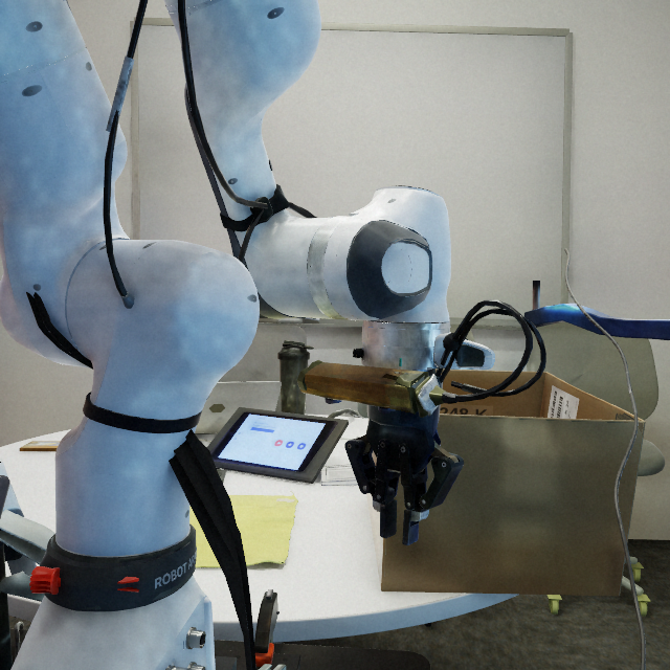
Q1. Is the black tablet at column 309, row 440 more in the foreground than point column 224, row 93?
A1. no

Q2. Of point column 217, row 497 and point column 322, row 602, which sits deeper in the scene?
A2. point column 322, row 602

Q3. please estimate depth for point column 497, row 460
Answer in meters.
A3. about 1.071 metres

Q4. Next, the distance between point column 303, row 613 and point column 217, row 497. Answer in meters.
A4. about 0.484 metres

